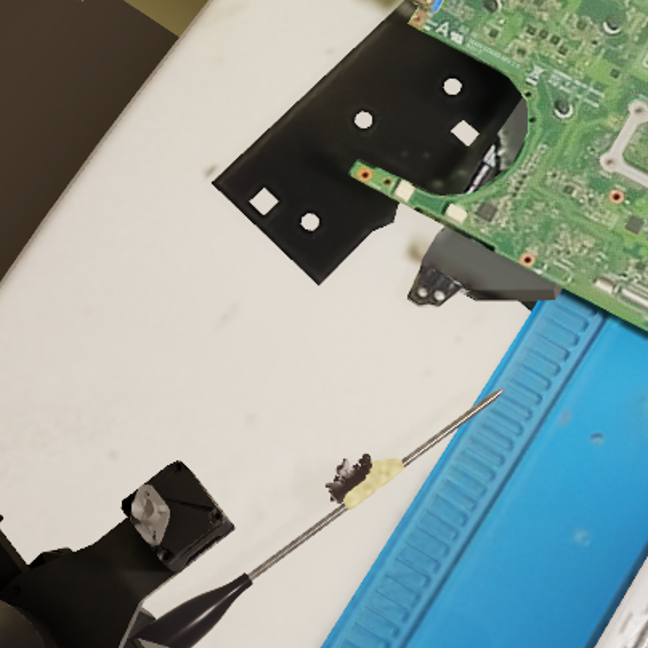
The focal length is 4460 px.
How far do you reckon the thin black-handled screwdriver @ [178, 634] is from the green motherboard @ [634, 164]?
Close to 24 cm.

What is the depth value of the green motherboard @ [634, 164]?
Depth: 160 cm.

Please give distance of the spot at [462, 28] from the spot at [587, 273].
10 cm or so.

400 cm — is the thin black-handled screwdriver @ [178, 634] closer than that to the camera?
Yes

Give me the range from the camera to the spot at [611, 307].
Estimated at 159 cm.

From the camera, how far is the spot at [462, 28]?
Looks like 162 cm.

I want to know how far the spot at [445, 174] is from the spot at [534, 275].
Around 6 cm, point to point.

Checking: how far is the spot at [534, 275] from my camera right now?
160 cm, roughly.

